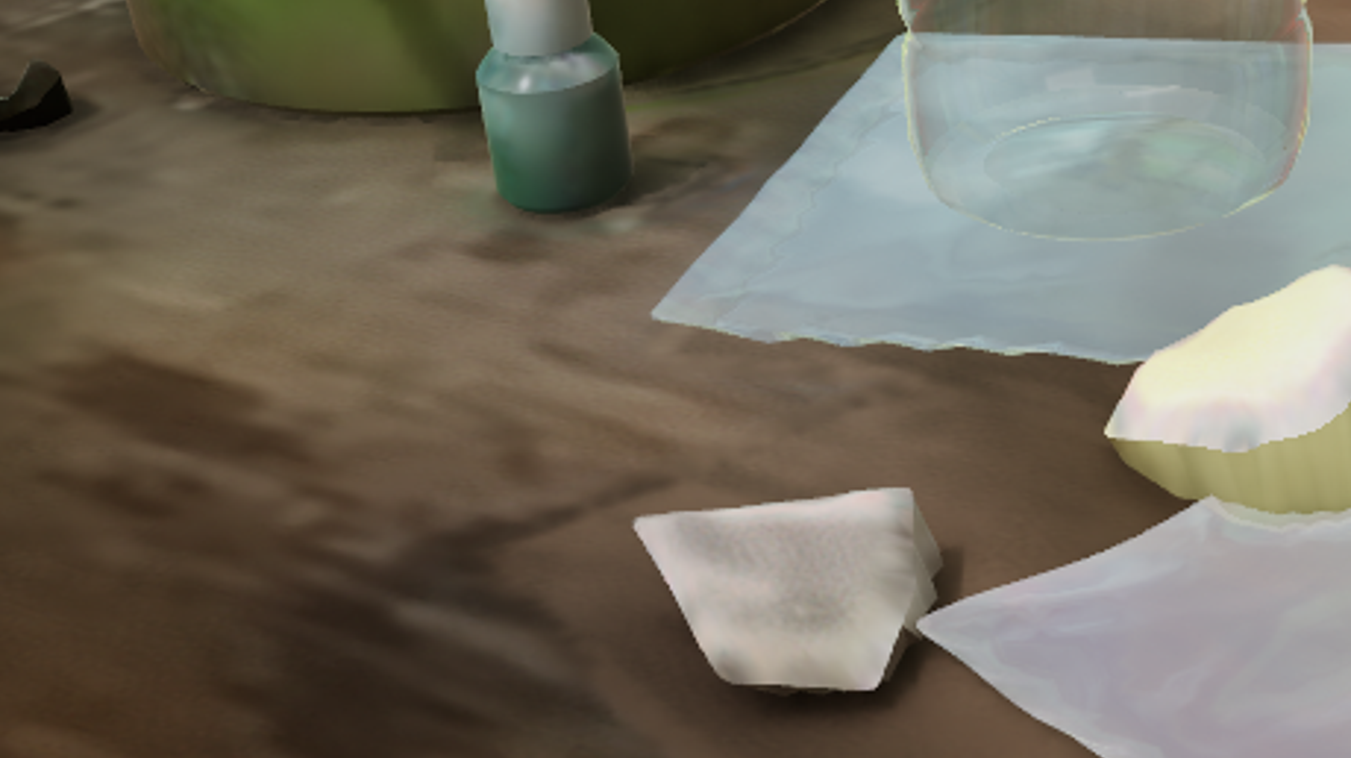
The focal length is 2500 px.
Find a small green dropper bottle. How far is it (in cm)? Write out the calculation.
Pixel: (565, 124)
Edge pixels: (545, 56), (568, 211)
Size in the image = √((568 - 545)² + (211 - 56)²) = 157 px
Real size ≈ 2.6 cm
Depth = focal length × real size / size in the image = 2500 × 2.6 / 157 = 41.4 cm
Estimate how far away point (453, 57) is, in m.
0.458
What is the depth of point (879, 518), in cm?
30.9
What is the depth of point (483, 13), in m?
0.454
